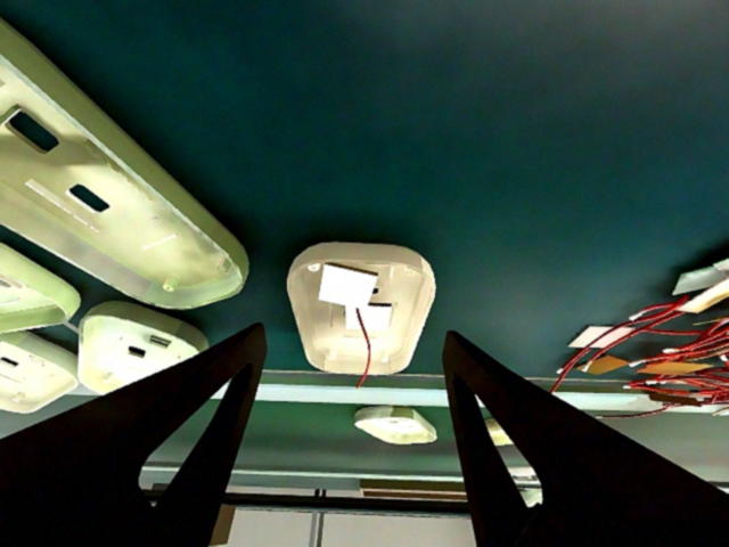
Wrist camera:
At what distance from the camera does the spot at pixel (693, 242) appear?
(1) 10.2 cm
(2) 18.4 cm
(1) 10.2 cm
Estimate depth: the spot at pixel (142, 384).
(1) 28.3 cm
(2) 59.5 cm
(3) 13.5 cm
(4) 6.4 cm
(4) 6.4 cm
What distance separates the spot at pixel (533, 309) from the camera?
(1) 13.7 cm
(2) 7.2 cm
(1) 13.7 cm
how far away is the spot at pixel (689, 202) from the camera in this shot
(1) 39.2 cm
(2) 81.8 cm
(3) 18.8 cm
(4) 9.0 cm
(4) 9.0 cm
Quick one: the spot at pixel (614, 293) or the spot at pixel (711, 166), which is farther out from the camera?
(1) the spot at pixel (614, 293)
(2) the spot at pixel (711, 166)
(1) the spot at pixel (614, 293)
What's the depth of the spot at pixel (481, 394) in this frame?
(1) 3.3 cm
(2) 5.1 cm
(3) 12.4 cm
(4) 7.9 cm
(4) 7.9 cm
